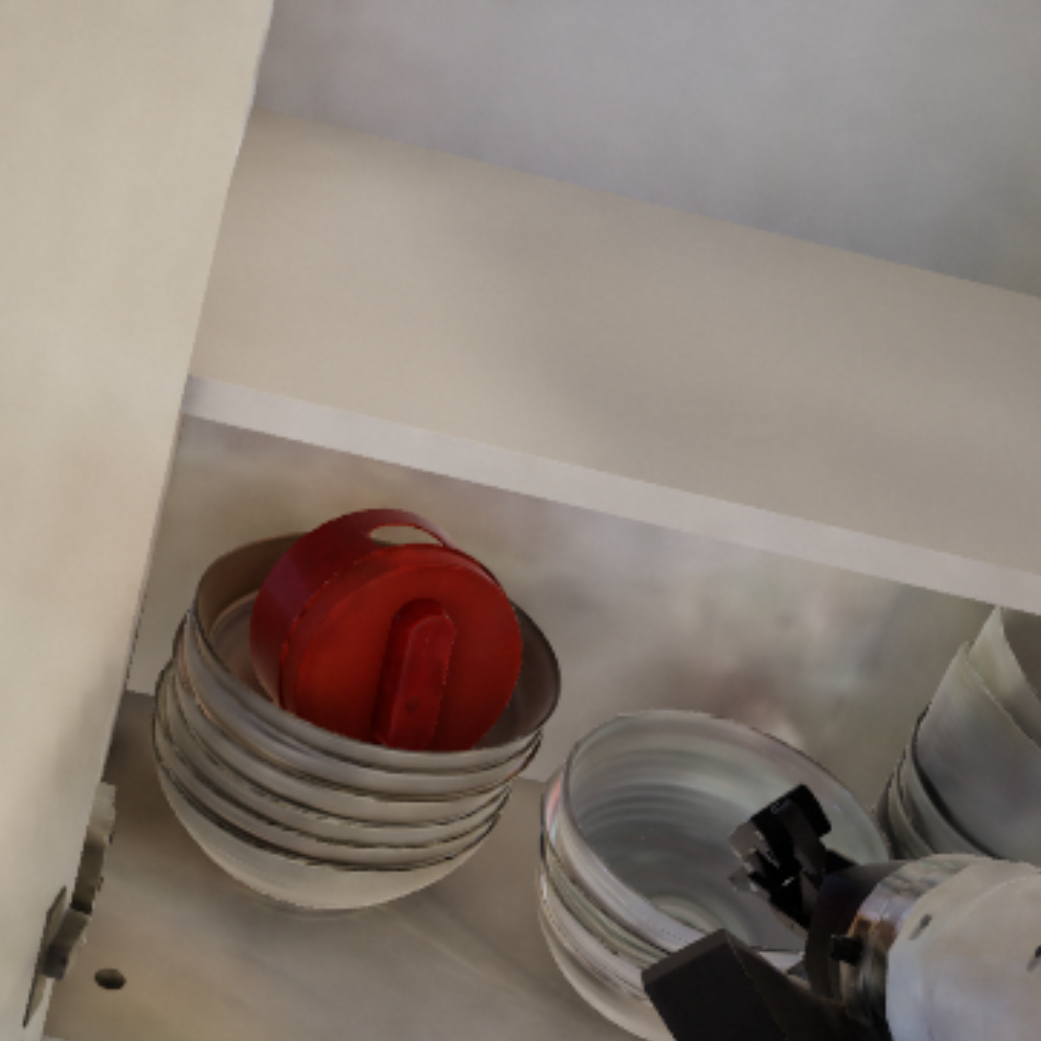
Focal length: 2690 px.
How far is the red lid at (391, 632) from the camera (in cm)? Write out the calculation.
Physical size ≈ 13.2 cm
Opposite edges: (270, 572), (511, 692)
Apparent size = √((511 − 270)² + (692 − 572)²) = 269 px
Distance from the camera = focal length × physical size ÷ apparent size = 2690 × 13.2 ÷ 269 = 132.0 cm
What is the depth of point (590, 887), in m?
1.279
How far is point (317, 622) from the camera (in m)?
1.251
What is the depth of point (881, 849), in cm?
134.2
